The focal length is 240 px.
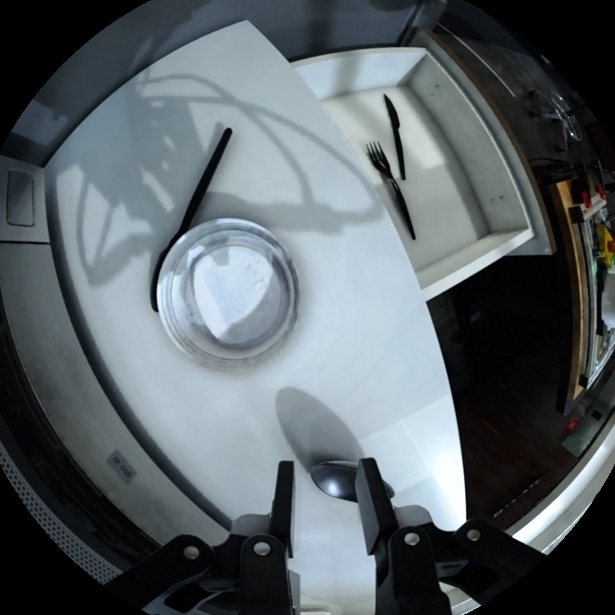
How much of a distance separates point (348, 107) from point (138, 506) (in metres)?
0.515

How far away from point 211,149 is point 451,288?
1.181 meters

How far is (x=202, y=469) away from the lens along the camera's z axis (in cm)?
17.5

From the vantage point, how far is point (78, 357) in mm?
124

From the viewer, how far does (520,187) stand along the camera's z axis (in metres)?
0.200

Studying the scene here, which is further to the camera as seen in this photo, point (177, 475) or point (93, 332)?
point (177, 475)

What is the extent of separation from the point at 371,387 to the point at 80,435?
220mm

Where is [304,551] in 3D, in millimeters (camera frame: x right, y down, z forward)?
(-5, 336, 203)

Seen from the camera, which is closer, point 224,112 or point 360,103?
point 224,112

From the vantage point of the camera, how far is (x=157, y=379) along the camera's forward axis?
6.33 inches

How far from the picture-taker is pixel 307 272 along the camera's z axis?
150 millimetres

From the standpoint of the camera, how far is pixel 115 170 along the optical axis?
13.4 cm

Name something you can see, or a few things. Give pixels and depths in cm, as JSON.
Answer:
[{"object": "black knife", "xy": [387, 101], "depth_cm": 25.7}, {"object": "black spoon", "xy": [204, 187], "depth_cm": 13.5}, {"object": "small round container", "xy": [256, 311], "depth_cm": 15.1}, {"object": "black fork", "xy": [379, 164], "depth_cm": 27.6}]

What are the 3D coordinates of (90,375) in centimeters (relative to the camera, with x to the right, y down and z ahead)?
(-17.6, 5.5, 13.1)

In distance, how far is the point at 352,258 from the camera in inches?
5.89

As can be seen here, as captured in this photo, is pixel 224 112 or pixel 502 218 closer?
pixel 224 112

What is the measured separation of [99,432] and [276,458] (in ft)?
0.485

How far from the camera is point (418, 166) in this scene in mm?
278
